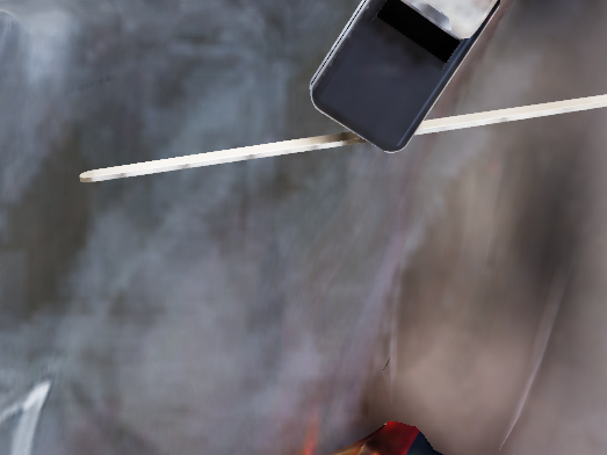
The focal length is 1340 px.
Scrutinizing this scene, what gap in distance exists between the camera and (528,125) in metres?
0.421

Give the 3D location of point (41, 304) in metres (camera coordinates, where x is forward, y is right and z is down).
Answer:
(0.399, -0.078, 0.023)

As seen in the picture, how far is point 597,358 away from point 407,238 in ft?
0.244

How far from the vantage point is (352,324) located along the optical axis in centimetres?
46.6

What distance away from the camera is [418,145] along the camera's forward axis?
44.4cm

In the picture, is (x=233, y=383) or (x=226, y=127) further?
(x=233, y=383)

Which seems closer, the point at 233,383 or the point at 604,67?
the point at 604,67

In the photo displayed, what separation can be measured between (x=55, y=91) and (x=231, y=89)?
6.4 cm

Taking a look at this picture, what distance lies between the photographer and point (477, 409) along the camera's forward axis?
48.6 centimetres

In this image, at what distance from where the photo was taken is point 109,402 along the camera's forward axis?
0.424 m

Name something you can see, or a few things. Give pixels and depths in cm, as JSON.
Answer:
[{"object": "wooden coffee stirrer", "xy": [309, 145], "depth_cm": 27.2}]

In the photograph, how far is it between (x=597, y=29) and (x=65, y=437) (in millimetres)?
202

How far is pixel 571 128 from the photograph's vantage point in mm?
410

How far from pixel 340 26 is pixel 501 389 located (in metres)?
0.145

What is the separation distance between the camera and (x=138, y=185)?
0.407m

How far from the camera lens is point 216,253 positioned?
0.437m

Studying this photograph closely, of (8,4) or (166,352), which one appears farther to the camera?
(166,352)

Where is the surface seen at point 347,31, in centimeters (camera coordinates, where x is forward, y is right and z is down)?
(26.5, 0.9, -3.9)
